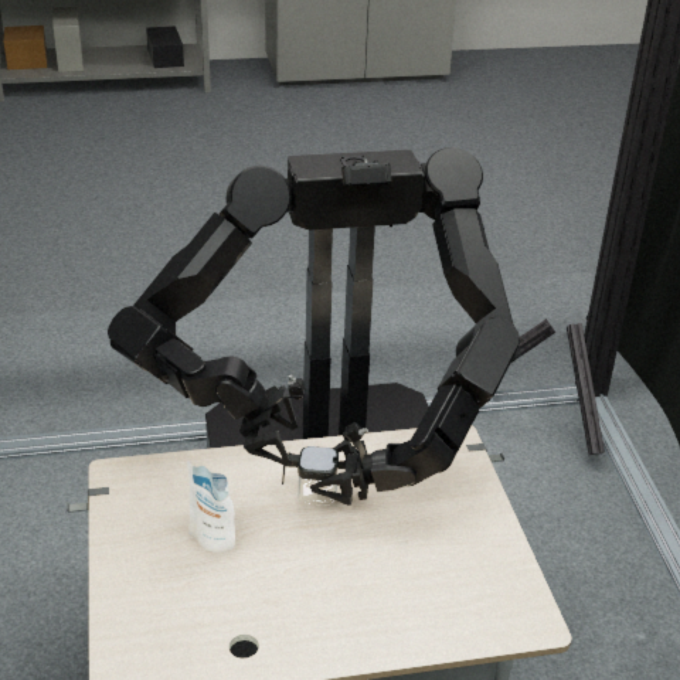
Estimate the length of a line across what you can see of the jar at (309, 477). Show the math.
True size ≈ 10.9 cm
Opposite edges: (307, 504), (312, 446)
Size in pixels = √((312 - 307)² + (504 - 446)²) = 58 px
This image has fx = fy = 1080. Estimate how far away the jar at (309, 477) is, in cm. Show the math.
Distance = focal length × true size / size in pixels = 1080 × 10.9 / 58 = 203.0 cm
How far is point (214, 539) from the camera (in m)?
1.961
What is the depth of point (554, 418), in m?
3.338
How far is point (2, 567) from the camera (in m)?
2.770
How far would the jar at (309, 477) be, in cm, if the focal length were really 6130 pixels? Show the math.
Distance = focal length × true size / size in pixels = 6130 × 10.9 / 58 = 1152.0 cm
